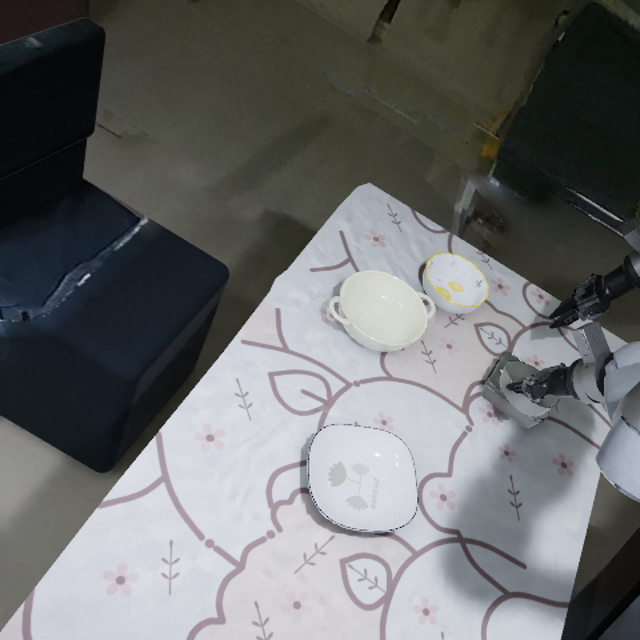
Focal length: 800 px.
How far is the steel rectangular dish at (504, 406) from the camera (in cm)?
146.0
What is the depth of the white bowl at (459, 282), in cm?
163.5
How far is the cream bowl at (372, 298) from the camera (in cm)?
147.2
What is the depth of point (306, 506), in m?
1.23
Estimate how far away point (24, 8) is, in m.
2.37
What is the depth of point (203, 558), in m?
1.12
